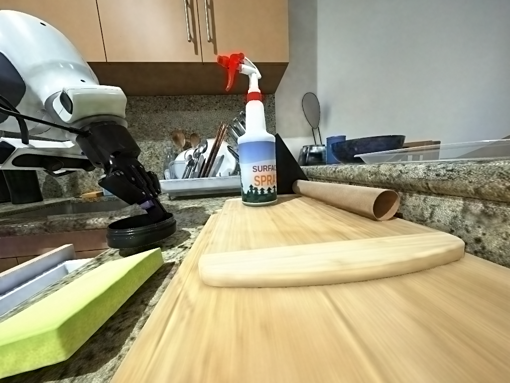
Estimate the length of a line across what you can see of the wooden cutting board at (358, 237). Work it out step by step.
True span ≈ 28.2 cm
Edges: (206, 243), (451, 234)
Apparent span = √((451 - 206)² + (243 - 234)²) = 245 px
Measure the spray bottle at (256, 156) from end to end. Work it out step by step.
True span ≈ 22.8 cm
Edges: (255, 99), (258, 206)
Apparent span = √((258 - 255)² + (206 - 99)²) = 107 px
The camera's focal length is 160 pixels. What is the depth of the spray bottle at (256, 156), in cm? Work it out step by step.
Distance from the camera = focal length · true span / apparent span = 160 · 22.8 / 107 = 34.1 cm
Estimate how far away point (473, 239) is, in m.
0.174
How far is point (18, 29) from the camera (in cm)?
22.0
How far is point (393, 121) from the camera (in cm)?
116.0
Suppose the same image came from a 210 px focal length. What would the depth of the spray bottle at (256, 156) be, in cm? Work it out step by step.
Distance from the camera = focal length · true span / apparent span = 210 · 22.8 / 107 = 44.7 cm
